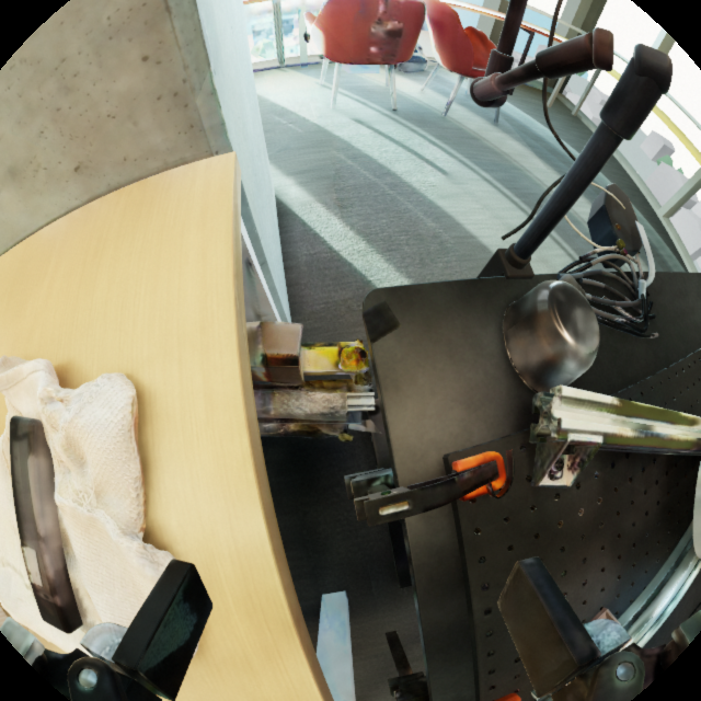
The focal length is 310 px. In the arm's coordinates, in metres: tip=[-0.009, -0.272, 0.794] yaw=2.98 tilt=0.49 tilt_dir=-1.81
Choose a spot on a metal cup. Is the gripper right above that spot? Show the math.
Metal cup: at (555, 344)
Going straight down, the gripper lands at: (339, 460)
Error right in the picture ≈ 0.151 m
Error up in the picture ≈ 0.101 m
Picture right, in the arm's axes = (cos(yaw), sin(yaw)) = (cos(2.98), sin(2.98)) = (-0.987, 0.161)
Picture up, in the arm's axes = (-sin(yaw), cos(yaw)) = (-0.161, -0.987)
Move = error right × picture right + error up × picture up = 0.151 × (-0.987, 0.161) + 0.101 × (-0.161, -0.987) = (-0.165, -0.075) m
New position = tip + move = (-0.009, -0.272) + (-0.165, -0.075) = (-0.174, -0.347) m
Distance to move = √((-0.165)² + (-0.075)²) = 0.181 m
Lined up (within 0.02 m)? 0.181 ≥ 0.02, so no
